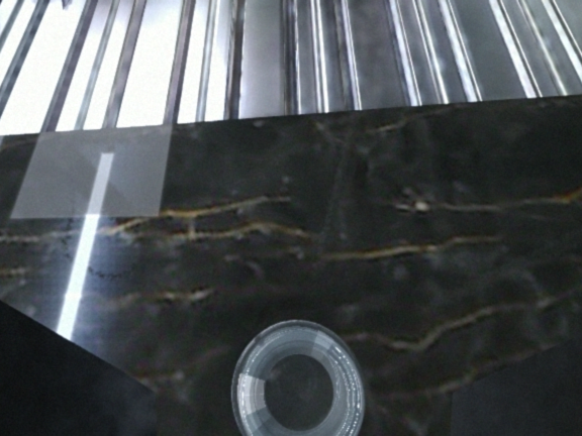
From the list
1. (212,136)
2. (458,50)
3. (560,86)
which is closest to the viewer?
(212,136)

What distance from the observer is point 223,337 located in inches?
6.53

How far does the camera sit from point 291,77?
0.25 m

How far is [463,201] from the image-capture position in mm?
197

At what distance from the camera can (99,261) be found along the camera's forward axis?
7.13 inches

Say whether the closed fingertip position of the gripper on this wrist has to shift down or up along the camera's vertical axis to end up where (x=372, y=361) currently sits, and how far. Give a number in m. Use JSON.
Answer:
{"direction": "down", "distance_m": 0.024}

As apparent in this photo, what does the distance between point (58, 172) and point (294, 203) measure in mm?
146

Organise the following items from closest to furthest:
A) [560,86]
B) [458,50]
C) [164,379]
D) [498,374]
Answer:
[498,374] < [164,379] < [560,86] < [458,50]

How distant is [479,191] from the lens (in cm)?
20.0

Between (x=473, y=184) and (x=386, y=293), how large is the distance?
8.6cm

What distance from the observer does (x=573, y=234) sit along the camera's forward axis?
189 millimetres

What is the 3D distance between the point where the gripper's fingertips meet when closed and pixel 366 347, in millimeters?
97

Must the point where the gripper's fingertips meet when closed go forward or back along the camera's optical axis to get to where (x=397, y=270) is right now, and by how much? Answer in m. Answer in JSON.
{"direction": "forward", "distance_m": 0.105}

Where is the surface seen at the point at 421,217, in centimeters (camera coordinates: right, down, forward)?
(7.3, 0.0, 19.3)

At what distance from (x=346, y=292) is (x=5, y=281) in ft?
0.59

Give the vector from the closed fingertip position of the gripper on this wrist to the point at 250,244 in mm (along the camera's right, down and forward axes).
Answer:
(-25, -29, 110)

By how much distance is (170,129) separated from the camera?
0.22 m

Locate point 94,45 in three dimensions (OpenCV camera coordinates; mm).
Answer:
(-148, -129, 251)

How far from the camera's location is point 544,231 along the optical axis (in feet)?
0.62

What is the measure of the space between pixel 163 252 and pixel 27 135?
12.8cm

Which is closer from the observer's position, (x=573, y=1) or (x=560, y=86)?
(x=560, y=86)

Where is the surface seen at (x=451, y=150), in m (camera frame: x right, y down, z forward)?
(0.098, -0.041, 0.212)

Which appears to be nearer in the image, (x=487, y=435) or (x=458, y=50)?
(x=487, y=435)

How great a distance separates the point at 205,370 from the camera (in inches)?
6.29

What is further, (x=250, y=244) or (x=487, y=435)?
(x=250, y=244)

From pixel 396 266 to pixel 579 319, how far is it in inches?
3.51

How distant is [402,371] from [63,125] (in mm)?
249
